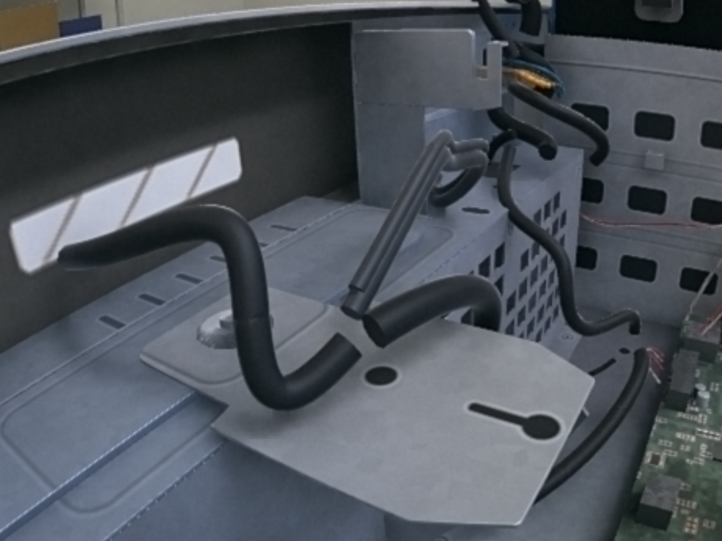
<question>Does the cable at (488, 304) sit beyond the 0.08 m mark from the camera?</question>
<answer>Yes</answer>
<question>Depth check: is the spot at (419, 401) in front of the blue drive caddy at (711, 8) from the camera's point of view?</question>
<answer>Yes</answer>
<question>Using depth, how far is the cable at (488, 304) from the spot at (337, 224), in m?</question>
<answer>0.074 m</answer>
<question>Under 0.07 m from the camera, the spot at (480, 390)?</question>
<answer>No</answer>
